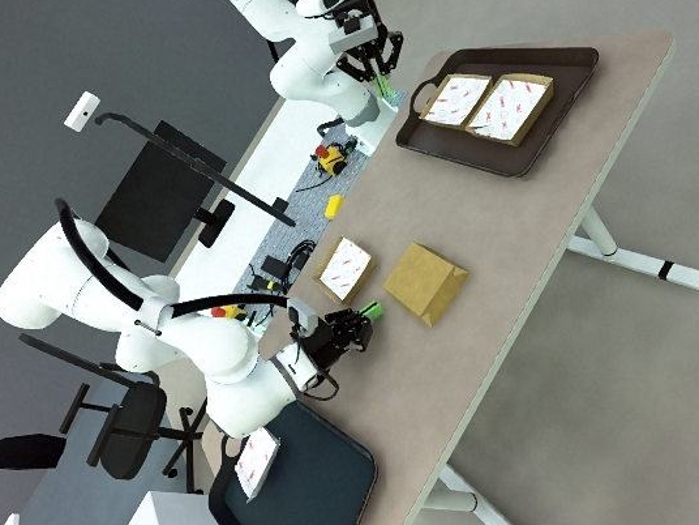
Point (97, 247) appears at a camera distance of 86.3 cm.
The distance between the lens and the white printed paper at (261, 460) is 92.9 cm.
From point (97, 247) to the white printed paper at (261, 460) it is 54.7 cm.
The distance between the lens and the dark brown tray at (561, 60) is 80.4 cm.
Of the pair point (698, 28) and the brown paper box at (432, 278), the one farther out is point (698, 28).
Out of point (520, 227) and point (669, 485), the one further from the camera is point (669, 485).
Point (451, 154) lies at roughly 92.0 cm from the camera.
